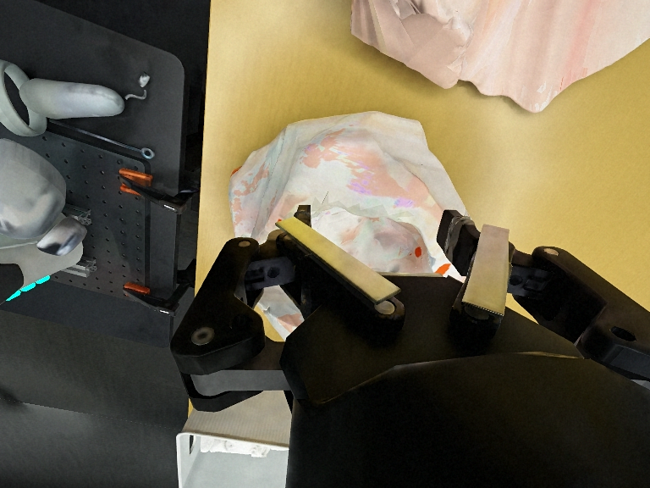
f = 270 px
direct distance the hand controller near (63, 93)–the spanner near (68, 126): 0.07 m
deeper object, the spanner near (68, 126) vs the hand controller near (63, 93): The spanner
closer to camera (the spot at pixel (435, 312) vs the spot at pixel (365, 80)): The spot at pixel (435, 312)
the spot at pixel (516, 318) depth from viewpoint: 0.08 m
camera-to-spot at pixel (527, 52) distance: 0.28 m
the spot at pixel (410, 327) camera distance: 0.08 m
